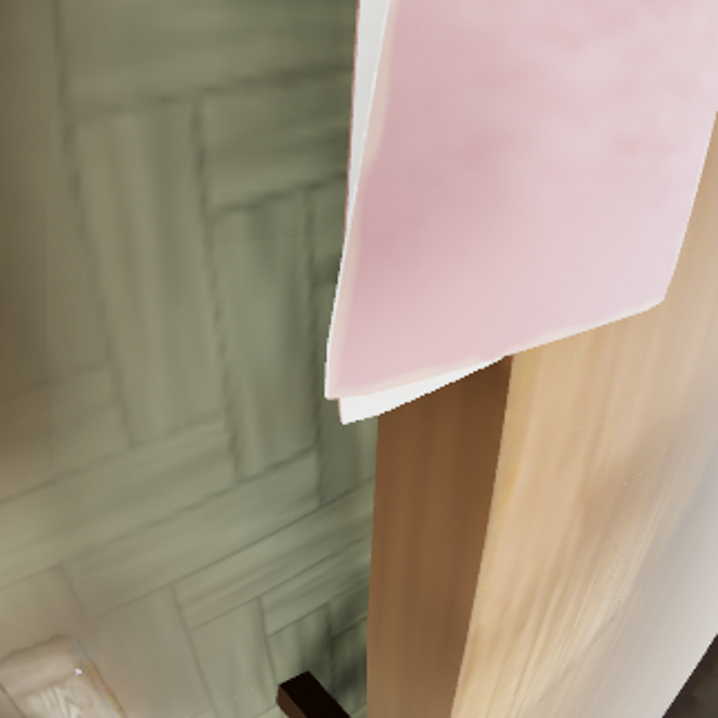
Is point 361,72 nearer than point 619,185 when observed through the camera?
Yes

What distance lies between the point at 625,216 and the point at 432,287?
0.047 meters

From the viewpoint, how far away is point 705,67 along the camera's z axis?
114 millimetres

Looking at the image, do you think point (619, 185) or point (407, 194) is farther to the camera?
point (619, 185)

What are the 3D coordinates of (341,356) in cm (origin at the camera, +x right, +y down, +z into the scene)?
(-0.2, 0.0, 8.6)

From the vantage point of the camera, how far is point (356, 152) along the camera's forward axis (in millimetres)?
78

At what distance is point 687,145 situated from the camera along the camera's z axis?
0.398 ft

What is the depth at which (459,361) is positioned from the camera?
0.335 ft

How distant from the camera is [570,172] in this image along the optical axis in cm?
9.9

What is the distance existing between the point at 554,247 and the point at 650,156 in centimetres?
2.8

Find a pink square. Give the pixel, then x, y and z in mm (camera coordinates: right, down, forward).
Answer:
(463, 247), at (14, -14, 91)

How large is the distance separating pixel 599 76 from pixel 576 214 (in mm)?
22

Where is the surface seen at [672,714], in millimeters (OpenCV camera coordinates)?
(430, 523, 863)

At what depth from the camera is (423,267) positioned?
8.8 centimetres

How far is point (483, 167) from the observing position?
8.6 cm

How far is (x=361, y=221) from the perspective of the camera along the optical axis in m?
0.078
